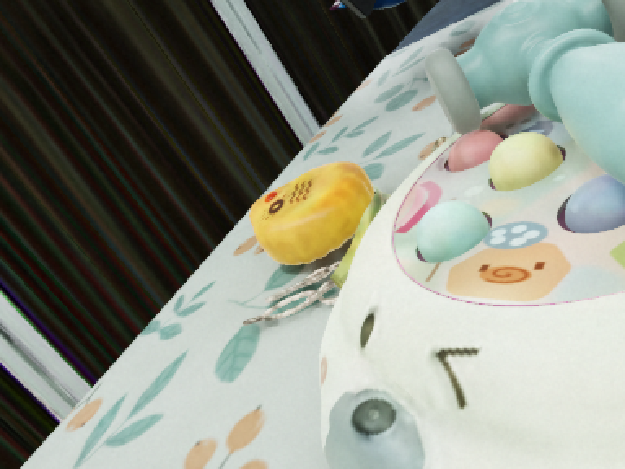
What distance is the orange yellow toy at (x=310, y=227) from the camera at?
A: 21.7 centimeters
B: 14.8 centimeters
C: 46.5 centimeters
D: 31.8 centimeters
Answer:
D
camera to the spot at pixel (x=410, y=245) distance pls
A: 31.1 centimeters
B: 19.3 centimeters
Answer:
B
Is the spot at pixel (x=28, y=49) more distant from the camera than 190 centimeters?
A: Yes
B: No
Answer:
B
